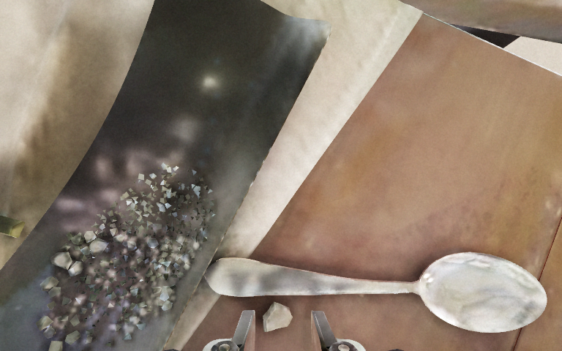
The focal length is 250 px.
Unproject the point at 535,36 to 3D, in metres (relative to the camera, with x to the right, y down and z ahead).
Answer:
(0.283, -0.155, 0.275)

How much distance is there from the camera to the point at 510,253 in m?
0.16

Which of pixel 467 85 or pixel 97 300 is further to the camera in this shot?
pixel 467 85

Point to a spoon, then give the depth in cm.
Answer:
[461, 288], 15.7 cm

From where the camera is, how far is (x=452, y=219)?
0.539 ft

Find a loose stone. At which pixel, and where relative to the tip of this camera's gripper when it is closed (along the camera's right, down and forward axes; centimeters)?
(271,321), offset (-0.7, 0.0, 0.6)

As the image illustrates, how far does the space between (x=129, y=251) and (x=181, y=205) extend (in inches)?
1.58

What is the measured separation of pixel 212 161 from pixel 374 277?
12.9 cm

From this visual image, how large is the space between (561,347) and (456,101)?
0.560ft

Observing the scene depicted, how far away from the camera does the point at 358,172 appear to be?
16.8cm

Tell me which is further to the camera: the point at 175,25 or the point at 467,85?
the point at 467,85

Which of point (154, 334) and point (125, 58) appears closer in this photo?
point (154, 334)

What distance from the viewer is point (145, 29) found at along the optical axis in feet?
0.49

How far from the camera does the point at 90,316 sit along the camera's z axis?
5.49 inches

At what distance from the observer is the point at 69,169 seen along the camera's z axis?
0.543ft

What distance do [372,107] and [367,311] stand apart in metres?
0.14

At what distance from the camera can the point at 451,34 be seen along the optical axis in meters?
0.18

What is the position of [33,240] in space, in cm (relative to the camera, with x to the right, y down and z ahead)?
(-14.4, 3.8, 14.3)

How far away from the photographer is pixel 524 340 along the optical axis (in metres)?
0.16
